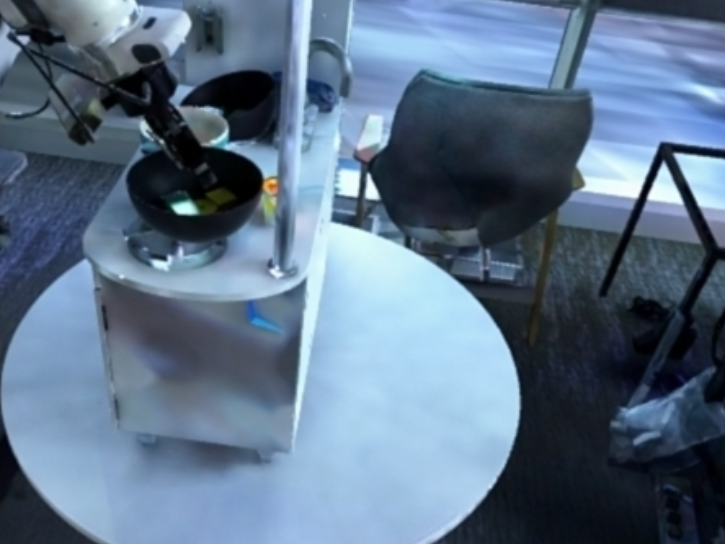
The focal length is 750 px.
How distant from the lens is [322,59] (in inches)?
52.02

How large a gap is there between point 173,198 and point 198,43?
1.531ft

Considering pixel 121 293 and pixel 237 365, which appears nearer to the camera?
pixel 121 293

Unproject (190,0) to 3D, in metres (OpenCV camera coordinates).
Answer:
(-0.292, -0.457, 1.275)

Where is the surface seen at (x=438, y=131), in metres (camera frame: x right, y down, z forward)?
(0.213, -0.398, 2.176)

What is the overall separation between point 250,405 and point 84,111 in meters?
0.53

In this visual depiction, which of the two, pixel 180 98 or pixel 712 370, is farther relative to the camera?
pixel 712 370

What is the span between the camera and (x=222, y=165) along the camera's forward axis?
1.01 meters

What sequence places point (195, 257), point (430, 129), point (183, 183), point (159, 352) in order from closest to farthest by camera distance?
point (195, 257) → point (183, 183) → point (159, 352) → point (430, 129)

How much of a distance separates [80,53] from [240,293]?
0.32m

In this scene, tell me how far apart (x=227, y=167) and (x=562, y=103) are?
1308 millimetres

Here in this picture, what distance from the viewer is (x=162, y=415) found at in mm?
1168

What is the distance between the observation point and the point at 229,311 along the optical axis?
102.9cm

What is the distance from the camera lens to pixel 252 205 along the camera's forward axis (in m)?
0.92

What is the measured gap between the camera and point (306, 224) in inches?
41.21

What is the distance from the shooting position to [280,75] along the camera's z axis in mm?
1298

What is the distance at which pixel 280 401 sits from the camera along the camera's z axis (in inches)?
44.40
